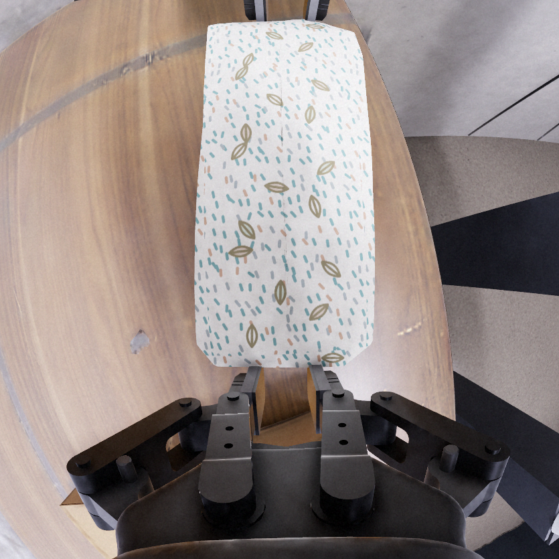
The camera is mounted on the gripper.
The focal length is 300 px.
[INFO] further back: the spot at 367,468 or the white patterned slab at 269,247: white patterned slab at 269,247
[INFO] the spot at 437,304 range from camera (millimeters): 227
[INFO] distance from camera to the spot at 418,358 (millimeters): 228
